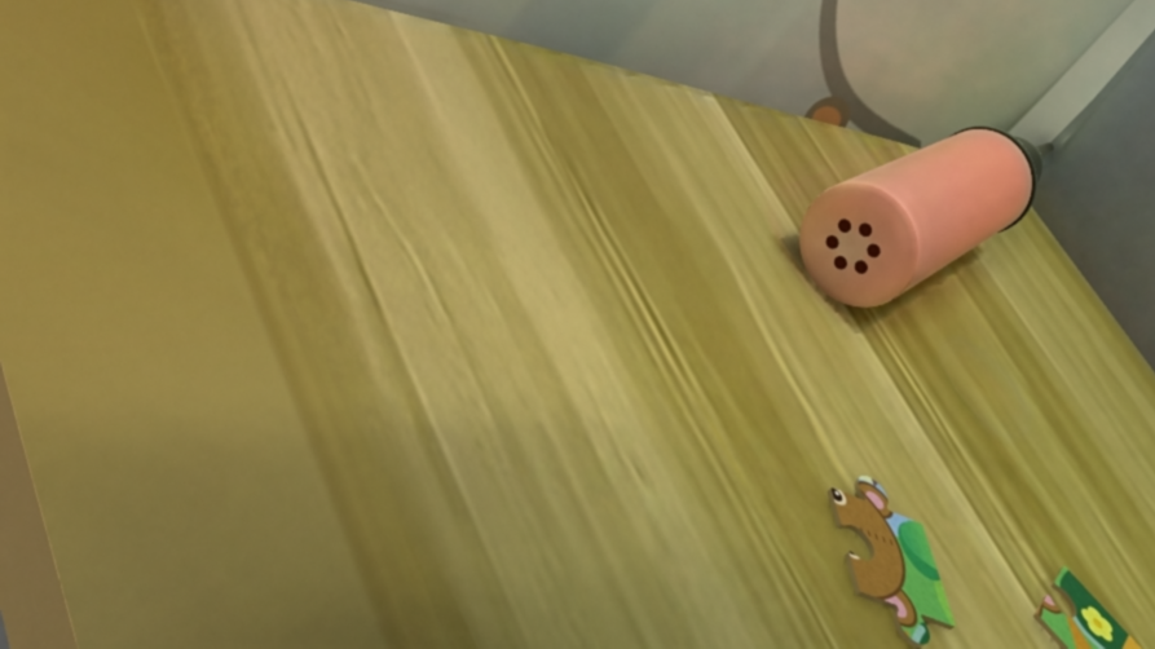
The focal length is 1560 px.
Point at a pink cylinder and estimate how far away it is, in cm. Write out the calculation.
Pixel: (898, 246)
Endpoints: (904, 156), (955, 259)
Span in the image = sqrt((955 - 904)^2 + (259 - 156)^2) = 115 px
Physical span ≈ 4.6 cm
Distance = focal length * physical span / span in the image = 1560 * 4.6 / 115 = 62.4 cm
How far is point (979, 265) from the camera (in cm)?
71.9
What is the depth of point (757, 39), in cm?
64.6
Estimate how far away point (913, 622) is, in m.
0.48
